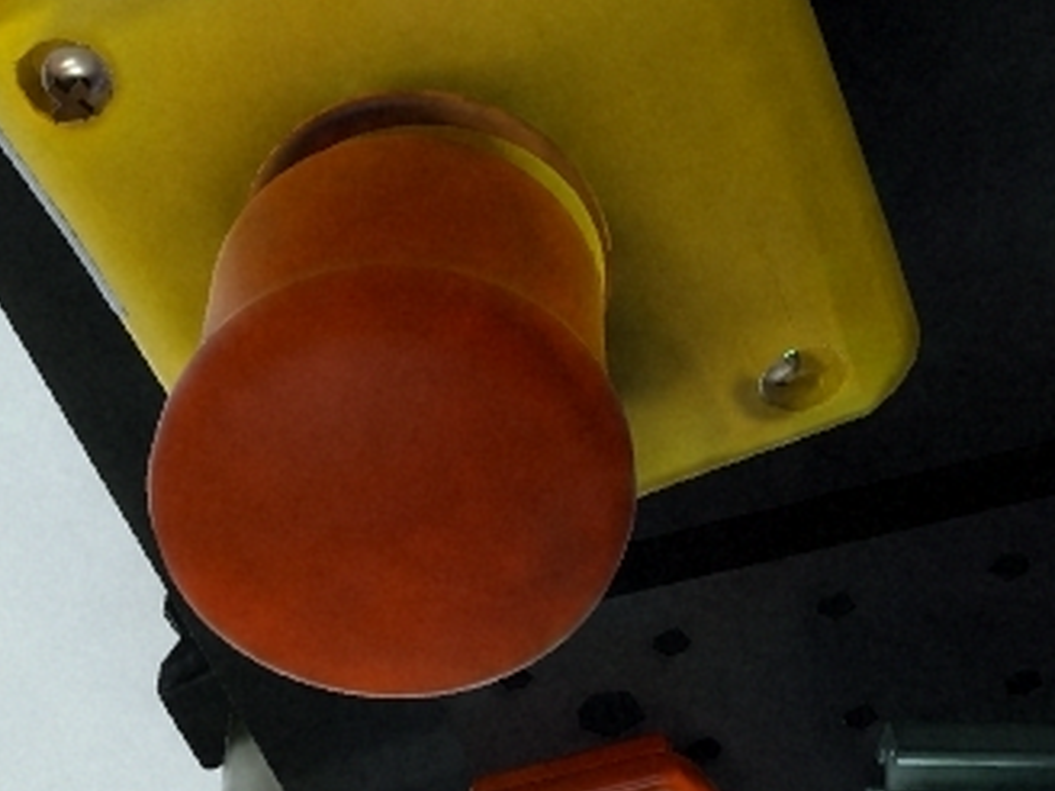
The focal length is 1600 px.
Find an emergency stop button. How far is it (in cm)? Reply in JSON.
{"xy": [487, 471], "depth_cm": 11.3}
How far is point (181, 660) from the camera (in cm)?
33.2
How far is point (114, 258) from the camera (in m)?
0.157
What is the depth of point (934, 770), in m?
0.254
